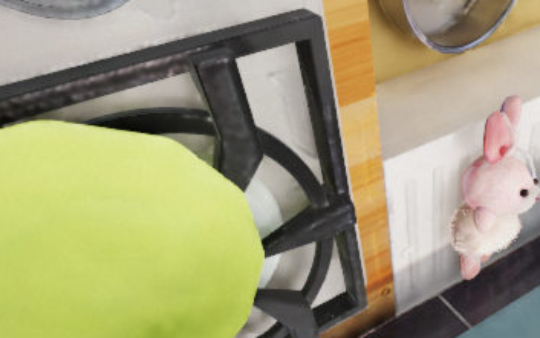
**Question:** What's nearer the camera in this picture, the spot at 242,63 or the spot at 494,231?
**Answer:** the spot at 242,63

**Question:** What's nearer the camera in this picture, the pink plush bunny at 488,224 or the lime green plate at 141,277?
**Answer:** the lime green plate

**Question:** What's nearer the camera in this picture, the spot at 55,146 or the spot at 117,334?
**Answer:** the spot at 55,146

